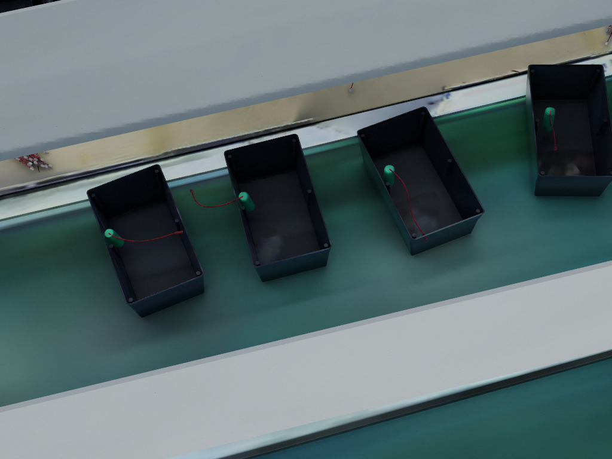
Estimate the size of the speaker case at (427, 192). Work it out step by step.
Actual size ≈ 27.7 cm
Edges: (389, 118), (451, 240)
Size in pixels = √((451 - 389)² + (240 - 118)²) = 137 px
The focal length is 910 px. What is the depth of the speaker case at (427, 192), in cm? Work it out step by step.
Depth = focal length × actual size / size in pixels = 910 × 27.7 / 137 = 184.0 cm
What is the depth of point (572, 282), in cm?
86.8
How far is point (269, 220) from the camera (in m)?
1.846
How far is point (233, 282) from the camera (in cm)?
178.9
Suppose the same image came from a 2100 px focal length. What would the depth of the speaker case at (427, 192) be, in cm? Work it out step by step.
Depth = focal length × actual size / size in pixels = 2100 × 27.7 / 137 = 424.6 cm
